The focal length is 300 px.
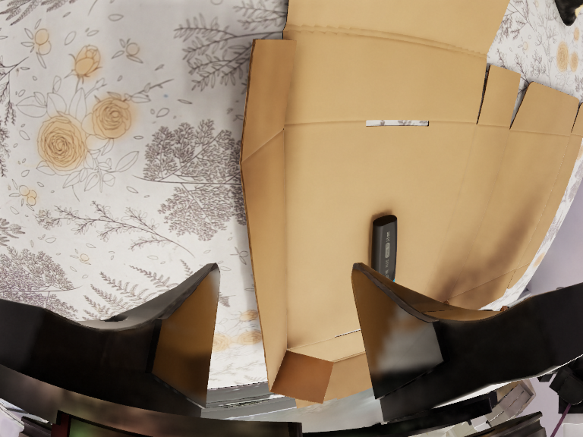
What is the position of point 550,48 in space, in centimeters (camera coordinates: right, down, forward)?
(28.8, -18.9, 19.9)

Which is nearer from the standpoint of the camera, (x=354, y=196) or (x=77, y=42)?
(x=77, y=42)

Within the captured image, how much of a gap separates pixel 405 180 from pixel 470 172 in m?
0.083

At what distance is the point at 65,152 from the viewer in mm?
151

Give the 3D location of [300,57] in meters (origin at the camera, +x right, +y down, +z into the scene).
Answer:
(0.006, -0.098, 0.162)

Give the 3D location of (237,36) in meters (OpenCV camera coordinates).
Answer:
(-0.032, -0.106, 0.148)

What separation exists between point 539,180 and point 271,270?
378 mm

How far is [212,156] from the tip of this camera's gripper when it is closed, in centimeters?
8.9

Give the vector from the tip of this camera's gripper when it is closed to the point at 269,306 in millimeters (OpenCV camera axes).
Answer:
(-15, 47, 78)

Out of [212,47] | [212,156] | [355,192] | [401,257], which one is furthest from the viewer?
[401,257]

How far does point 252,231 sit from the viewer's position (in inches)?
6.48

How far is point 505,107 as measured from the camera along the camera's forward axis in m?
0.223

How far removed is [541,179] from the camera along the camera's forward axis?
306mm

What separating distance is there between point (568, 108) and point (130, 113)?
474 mm

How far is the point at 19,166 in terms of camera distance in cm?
14.2

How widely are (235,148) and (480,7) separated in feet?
0.700

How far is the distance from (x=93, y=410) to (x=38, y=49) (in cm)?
19.9

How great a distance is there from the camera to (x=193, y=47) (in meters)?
0.144

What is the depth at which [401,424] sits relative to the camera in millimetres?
62

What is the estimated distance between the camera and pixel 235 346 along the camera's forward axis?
11.88 inches

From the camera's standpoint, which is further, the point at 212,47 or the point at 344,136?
the point at 344,136

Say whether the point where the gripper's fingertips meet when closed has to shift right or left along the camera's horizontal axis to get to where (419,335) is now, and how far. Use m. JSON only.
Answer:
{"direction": "right", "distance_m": 0.038}

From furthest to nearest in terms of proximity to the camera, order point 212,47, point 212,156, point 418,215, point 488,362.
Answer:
point 418,215 → point 212,156 → point 212,47 → point 488,362

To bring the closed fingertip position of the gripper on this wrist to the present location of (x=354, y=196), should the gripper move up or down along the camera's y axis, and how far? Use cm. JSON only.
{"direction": "up", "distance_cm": 3.8}

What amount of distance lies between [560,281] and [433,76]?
625 mm

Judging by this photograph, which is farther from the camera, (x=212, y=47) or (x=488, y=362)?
(x=212, y=47)

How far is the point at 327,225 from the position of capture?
24.0 cm
